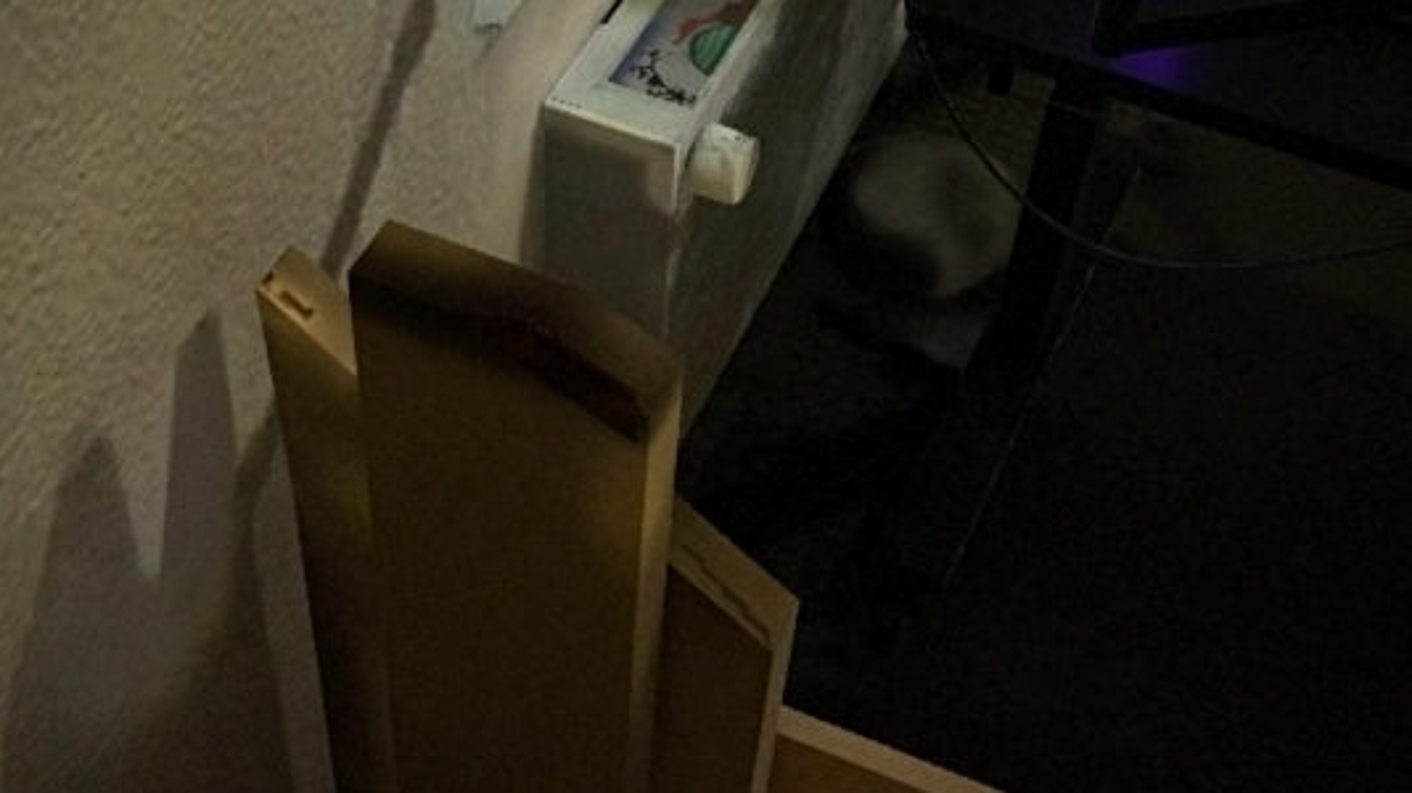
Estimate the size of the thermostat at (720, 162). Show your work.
Real span ≈ 6.0 cm
Opposite edges: (709, 198), (731, 129)
Span in the image = √((731 - 709)² + (198 - 129)²) = 72 px
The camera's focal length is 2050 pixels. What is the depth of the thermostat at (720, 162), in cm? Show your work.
Distance from the camera = focal length · real span / span in the image = 2050 · 6.0 / 72 = 170.8 cm
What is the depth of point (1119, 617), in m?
2.096
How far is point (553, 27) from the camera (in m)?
1.673
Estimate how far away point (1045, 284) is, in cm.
208.5
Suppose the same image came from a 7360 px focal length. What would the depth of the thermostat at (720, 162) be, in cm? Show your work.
Distance from the camera = focal length · real span / span in the image = 7360 · 6.0 / 72 = 613.3 cm
